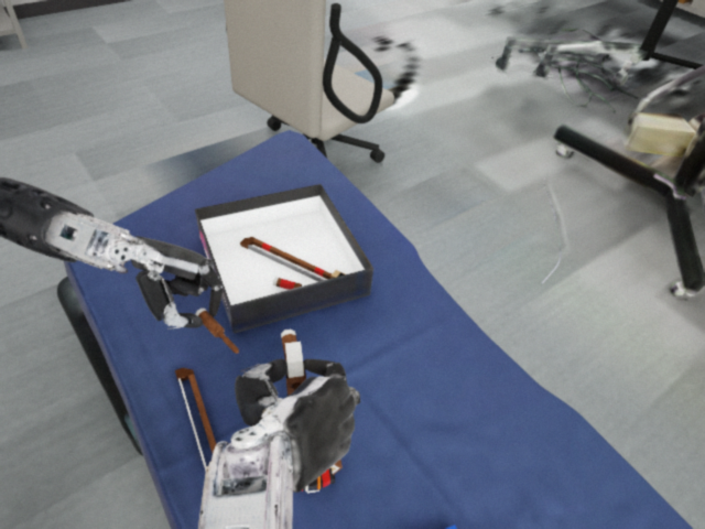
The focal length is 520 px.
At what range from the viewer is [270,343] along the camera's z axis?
0.88 meters

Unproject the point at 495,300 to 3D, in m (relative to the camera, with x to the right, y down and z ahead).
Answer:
(0.529, 0.133, 1.941)

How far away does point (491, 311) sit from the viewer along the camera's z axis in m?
1.90

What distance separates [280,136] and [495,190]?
137.8cm

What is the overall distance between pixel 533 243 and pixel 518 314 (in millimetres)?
415

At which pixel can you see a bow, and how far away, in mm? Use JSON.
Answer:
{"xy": [271, 249], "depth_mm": 1015}

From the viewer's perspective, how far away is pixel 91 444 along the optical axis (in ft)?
4.78

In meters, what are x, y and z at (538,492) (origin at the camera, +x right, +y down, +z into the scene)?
(0.264, 0.323, 0.744)

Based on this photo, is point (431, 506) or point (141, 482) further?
point (141, 482)

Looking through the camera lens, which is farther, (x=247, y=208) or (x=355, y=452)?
(x=247, y=208)

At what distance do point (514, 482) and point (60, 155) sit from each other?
2351 millimetres

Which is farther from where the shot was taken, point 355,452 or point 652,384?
point 652,384

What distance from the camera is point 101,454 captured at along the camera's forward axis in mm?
1441

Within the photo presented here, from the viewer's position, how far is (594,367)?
176.6 centimetres

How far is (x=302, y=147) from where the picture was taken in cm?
128.7

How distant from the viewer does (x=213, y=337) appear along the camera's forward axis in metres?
0.88

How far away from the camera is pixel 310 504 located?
709mm

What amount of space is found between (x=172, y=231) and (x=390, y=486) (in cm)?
64.2

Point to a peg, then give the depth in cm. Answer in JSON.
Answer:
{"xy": [213, 328], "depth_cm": 74.6}

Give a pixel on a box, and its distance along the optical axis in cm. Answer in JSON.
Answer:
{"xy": [326, 237], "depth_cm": 106.7}

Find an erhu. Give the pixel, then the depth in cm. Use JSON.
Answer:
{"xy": [295, 366], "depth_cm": 53.2}
